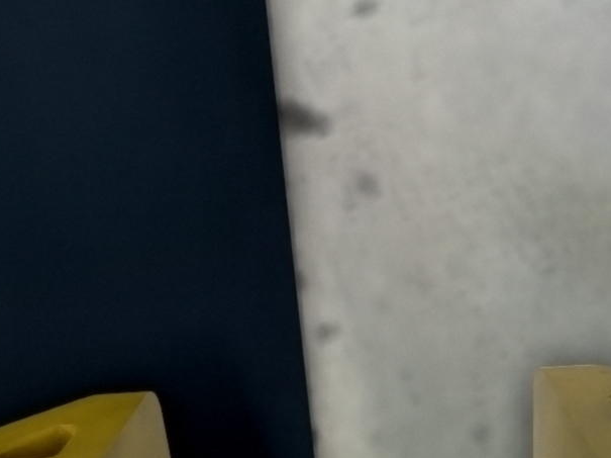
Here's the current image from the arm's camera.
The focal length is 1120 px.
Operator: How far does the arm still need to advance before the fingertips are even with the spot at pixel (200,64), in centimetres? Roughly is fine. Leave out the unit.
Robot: 3
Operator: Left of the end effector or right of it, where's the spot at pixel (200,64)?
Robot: left
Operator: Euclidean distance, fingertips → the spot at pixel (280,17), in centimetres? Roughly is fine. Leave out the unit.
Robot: 4
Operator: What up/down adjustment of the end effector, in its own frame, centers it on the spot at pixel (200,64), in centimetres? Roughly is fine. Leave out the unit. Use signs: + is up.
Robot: 2
